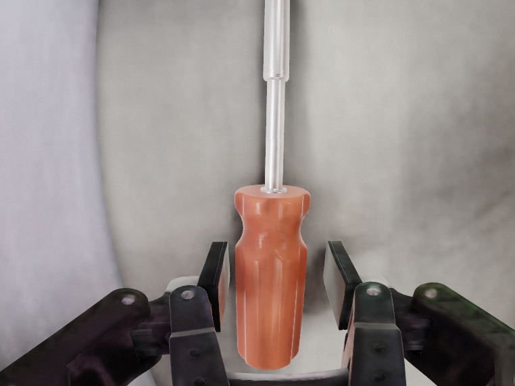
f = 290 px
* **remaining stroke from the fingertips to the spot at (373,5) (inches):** 0.2
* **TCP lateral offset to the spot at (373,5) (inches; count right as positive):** +1.7
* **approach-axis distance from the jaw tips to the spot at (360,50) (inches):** 0.2
